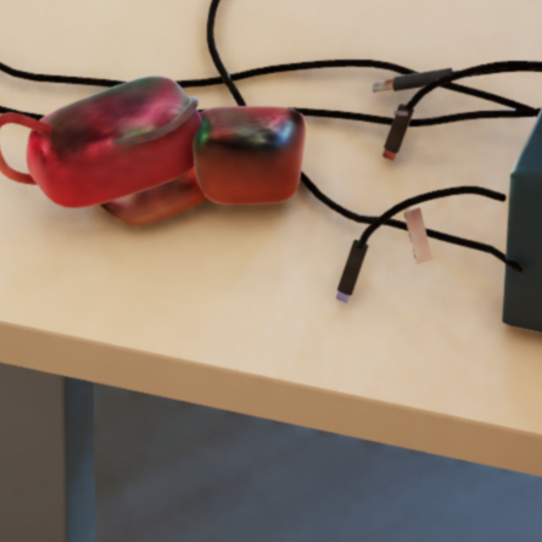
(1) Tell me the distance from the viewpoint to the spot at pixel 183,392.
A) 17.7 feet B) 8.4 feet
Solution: B
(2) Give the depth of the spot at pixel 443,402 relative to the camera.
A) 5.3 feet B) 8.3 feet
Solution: B
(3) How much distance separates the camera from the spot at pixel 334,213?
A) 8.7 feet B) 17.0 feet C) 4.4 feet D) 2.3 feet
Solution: A
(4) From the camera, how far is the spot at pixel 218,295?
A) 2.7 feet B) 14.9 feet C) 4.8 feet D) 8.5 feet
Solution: D
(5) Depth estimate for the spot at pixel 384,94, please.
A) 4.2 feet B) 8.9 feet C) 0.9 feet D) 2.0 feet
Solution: B
